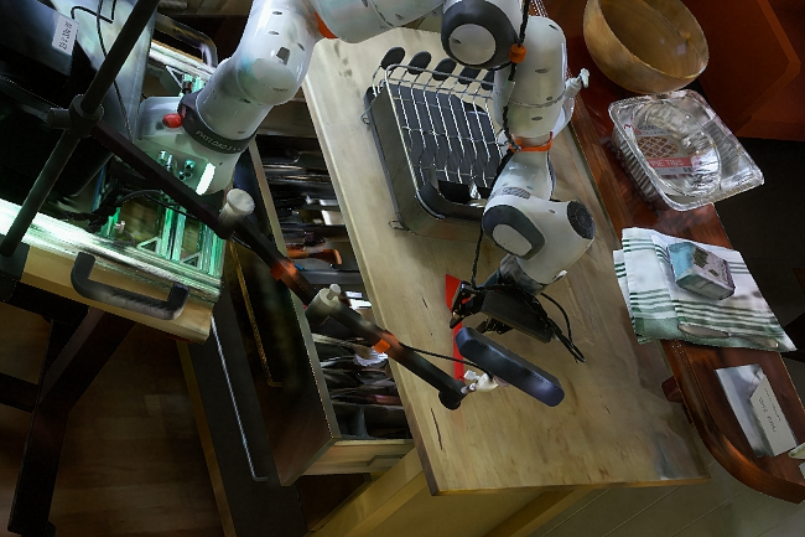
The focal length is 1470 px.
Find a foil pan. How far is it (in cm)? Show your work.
Location: (674, 169)
Edge pixels: (648, 101), (705, 195)
Span in pixels = √((705 − 648)² + (195 − 101)²) = 110 px
True span ≈ 22.8 cm
Distance from the camera = focal length × true span / span in pixels = 1470 × 22.8 / 110 = 304.7 cm
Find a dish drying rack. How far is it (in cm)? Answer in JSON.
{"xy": [405, 182], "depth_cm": 270.2}
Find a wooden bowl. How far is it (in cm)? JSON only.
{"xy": [626, 39], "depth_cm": 314.7}
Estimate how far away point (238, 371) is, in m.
3.158
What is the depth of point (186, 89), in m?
2.434
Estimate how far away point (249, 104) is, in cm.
232.7
